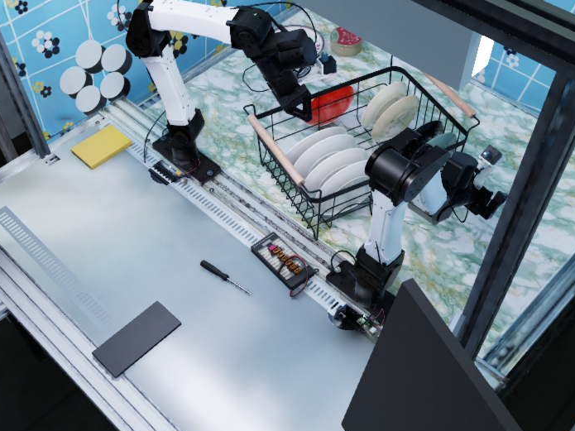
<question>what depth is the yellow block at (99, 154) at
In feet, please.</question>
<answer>roughly 5.7 ft</answer>
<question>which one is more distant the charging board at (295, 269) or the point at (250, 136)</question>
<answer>the point at (250, 136)</answer>
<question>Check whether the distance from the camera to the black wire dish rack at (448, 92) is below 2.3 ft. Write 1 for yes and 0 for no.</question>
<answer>0</answer>
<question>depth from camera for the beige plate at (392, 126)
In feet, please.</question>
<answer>roughly 5.6 ft</answer>
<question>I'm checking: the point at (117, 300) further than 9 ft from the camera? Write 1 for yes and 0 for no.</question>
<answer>0</answer>
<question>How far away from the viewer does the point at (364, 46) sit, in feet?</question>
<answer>roughly 6.7 ft</answer>
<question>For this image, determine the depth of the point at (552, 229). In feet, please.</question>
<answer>roughly 5.2 ft</answer>
